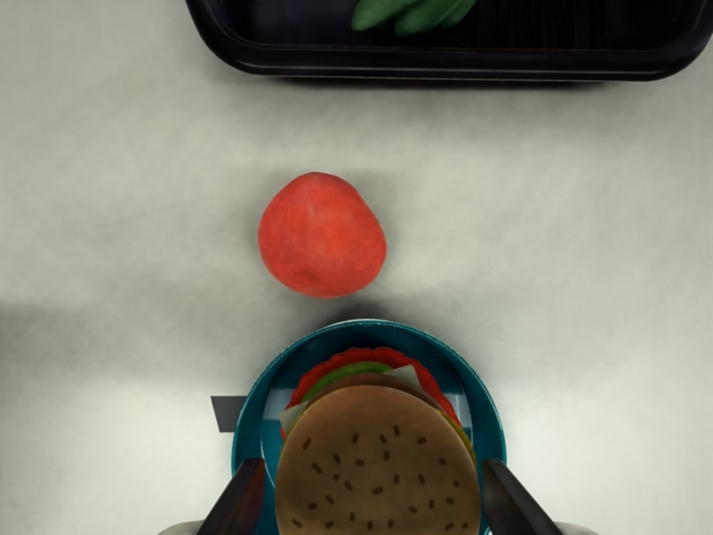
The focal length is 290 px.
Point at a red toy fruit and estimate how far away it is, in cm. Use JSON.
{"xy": [315, 237], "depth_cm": 9.9}
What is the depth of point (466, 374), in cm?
13.2
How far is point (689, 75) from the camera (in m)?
0.159
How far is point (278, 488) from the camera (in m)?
0.089
